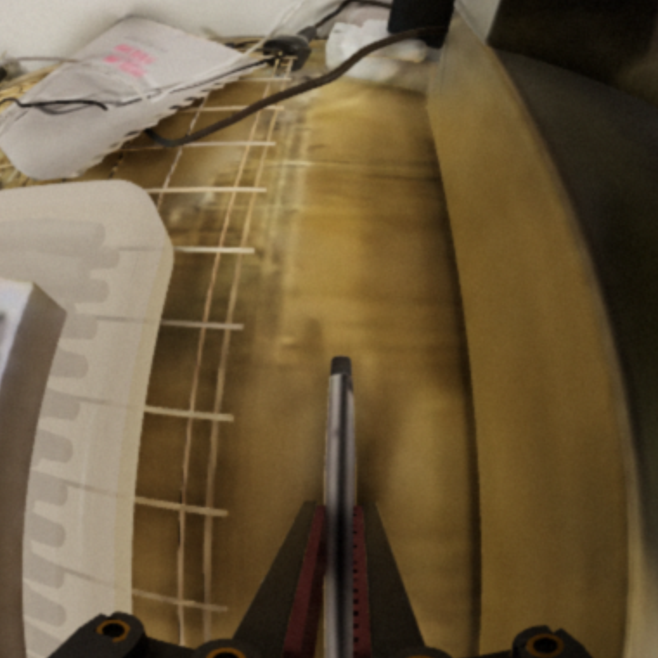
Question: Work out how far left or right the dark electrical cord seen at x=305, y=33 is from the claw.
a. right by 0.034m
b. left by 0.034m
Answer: b.

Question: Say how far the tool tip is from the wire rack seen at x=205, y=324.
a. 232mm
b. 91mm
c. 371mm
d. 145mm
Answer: b.

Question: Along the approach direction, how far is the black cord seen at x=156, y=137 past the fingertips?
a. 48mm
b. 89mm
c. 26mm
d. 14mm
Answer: a.

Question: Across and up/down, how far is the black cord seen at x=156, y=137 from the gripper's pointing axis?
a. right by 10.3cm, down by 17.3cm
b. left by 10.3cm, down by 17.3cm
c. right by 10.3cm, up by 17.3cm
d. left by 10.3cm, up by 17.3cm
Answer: d.

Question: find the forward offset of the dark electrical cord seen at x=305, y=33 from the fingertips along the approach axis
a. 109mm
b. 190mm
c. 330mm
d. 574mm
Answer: a.

